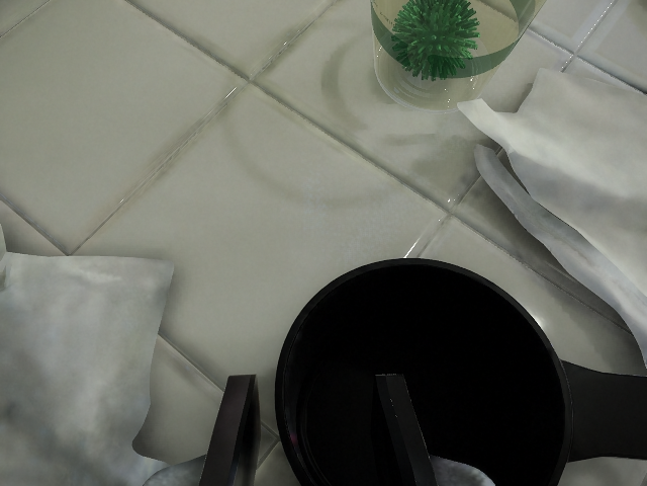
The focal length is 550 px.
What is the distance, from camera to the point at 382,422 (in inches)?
4.87

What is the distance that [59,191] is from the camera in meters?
0.234

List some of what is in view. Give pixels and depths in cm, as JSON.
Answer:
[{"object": "white paper towel", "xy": [578, 177], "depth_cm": 21.7}]

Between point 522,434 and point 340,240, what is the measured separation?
0.100 meters

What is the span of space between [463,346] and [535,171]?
0.249 feet

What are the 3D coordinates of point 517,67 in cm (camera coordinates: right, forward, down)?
(9.2, 26.4, -8.4)

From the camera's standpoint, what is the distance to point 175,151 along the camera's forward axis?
245 mm

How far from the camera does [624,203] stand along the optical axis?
21.9cm

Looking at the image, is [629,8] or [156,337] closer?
[156,337]

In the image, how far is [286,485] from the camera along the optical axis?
7.50 inches

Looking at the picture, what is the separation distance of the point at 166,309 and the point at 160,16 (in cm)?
15.1

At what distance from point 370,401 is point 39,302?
12.2cm

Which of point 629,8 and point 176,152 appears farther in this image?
point 629,8

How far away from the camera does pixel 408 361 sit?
8.10 inches

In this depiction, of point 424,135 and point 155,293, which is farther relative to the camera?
point 424,135

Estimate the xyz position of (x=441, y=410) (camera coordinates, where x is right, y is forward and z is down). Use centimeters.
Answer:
(4.2, 19.9, 6.0)

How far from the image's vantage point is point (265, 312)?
0.215 meters

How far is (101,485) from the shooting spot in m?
0.177
